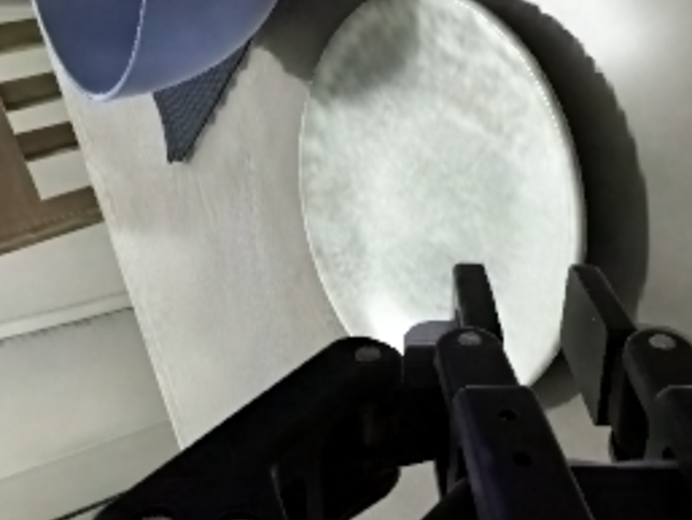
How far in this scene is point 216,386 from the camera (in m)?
0.453

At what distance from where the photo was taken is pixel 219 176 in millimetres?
383

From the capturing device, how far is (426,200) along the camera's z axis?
0.782 feet

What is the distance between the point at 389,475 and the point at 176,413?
1.429ft

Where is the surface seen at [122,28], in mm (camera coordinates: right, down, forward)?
(-95, -100, 318)

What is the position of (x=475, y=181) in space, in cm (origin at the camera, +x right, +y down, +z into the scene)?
(4.2, -2.4, 21.7)

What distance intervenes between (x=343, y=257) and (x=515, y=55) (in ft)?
0.396

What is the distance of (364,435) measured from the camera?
0.118m

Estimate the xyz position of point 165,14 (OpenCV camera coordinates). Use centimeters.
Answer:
(-5.4, -7.5, 22.2)

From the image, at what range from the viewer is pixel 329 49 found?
252 millimetres

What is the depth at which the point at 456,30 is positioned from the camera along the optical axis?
20.5 cm

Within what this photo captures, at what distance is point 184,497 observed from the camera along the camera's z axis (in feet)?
0.287

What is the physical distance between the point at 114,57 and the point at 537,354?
0.714 feet

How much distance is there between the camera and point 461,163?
0.220 m

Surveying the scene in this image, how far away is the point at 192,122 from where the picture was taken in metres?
0.390

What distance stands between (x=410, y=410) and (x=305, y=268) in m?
0.211
